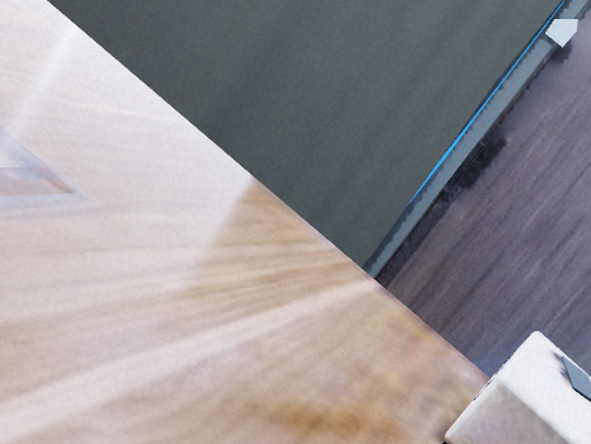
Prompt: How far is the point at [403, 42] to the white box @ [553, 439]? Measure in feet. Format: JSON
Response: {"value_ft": 4.7}

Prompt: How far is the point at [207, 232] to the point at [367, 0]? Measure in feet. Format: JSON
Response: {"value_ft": 4.5}

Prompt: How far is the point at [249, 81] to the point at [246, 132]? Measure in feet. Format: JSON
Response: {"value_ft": 0.3}

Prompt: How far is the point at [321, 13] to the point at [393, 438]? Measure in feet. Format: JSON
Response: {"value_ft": 4.9}

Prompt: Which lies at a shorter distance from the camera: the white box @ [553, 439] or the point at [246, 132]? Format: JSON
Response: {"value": "white box @ [553, 439]"}

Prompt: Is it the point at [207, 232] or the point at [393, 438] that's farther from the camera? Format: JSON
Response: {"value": "point at [207, 232]"}

